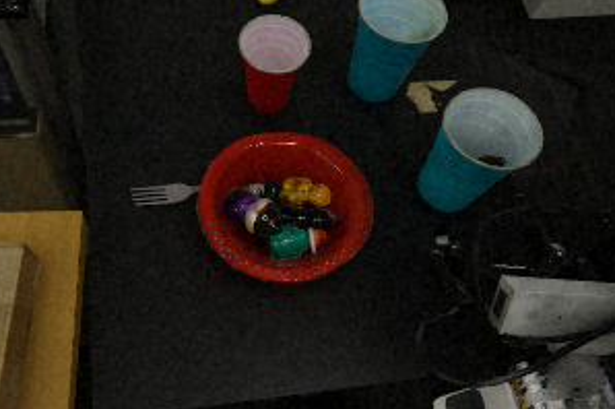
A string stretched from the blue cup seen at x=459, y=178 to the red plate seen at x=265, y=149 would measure 202 mm.
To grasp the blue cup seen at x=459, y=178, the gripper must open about 88 mm.
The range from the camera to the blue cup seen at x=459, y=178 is 544 mm.
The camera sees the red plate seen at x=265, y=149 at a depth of 582 mm.
